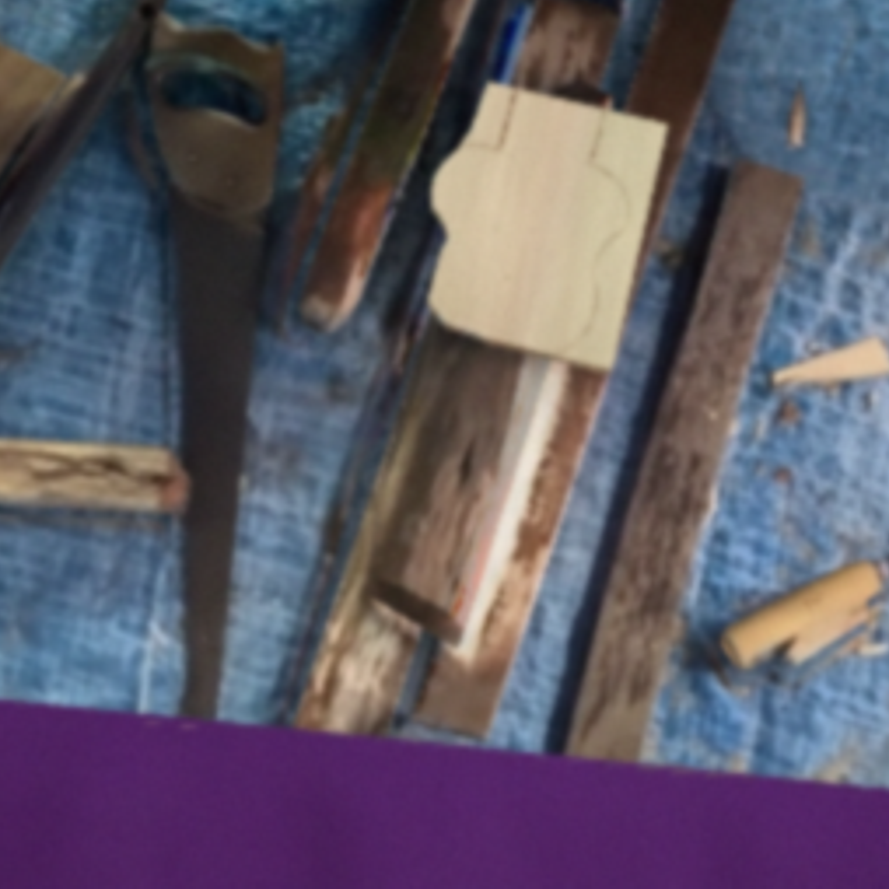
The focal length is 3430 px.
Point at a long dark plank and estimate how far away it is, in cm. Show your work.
Position in the image: (680, 474)
Endpoints: (655, 455), (727, 475)
Span in the image = sqrt((727 - 655)^2 + (475 - 455)^2) = 75 px
Real span ≈ 5.1 cm
Distance = focal length * real span / span in the image = 3430 * 5.1 / 75 = 233.2 cm
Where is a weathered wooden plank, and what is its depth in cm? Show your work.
Position in the image: (414, 568)
Endpoints: (404, 615), (489, 344)
Span in the image = sqrt((489 - 404)^2 + (615 - 344)^2) = 284 px
Real span ≈ 19.1 cm
Distance = focal length * real span / span in the image = 3430 * 19.1 / 284 = 230.7 cm
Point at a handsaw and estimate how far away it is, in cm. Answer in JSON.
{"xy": [211, 201], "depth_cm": 236.3}
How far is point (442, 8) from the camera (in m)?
2.38
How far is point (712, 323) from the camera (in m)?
2.35
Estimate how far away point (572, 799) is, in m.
1.64
